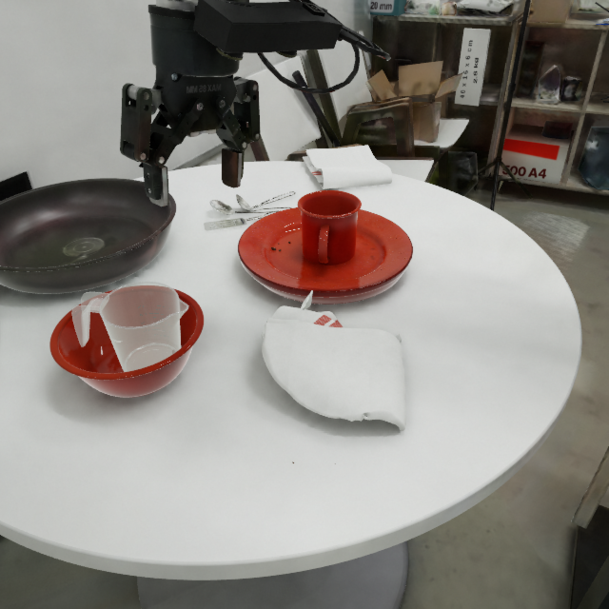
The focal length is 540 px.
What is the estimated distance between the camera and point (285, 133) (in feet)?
6.33

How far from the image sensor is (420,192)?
3.370ft

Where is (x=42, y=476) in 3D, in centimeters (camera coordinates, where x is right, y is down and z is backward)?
(-24.7, 16.2, -50.7)

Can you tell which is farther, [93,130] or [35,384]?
[93,130]

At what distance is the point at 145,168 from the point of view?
47.5cm

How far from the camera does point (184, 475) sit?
505 millimetres

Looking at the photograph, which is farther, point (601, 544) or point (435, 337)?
point (601, 544)

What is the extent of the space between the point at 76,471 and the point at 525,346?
515 millimetres

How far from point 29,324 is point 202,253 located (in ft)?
0.88

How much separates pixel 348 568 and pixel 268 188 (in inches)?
32.24

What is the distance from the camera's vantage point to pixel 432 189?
1037mm

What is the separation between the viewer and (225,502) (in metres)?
0.48

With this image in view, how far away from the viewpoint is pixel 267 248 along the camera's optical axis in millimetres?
819

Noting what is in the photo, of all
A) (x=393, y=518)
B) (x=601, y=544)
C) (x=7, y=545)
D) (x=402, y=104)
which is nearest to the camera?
(x=393, y=518)

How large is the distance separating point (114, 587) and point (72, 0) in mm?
1272

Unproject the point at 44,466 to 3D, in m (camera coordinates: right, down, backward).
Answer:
(-0.250, 0.156, -0.516)

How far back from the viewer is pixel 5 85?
107.9 centimetres
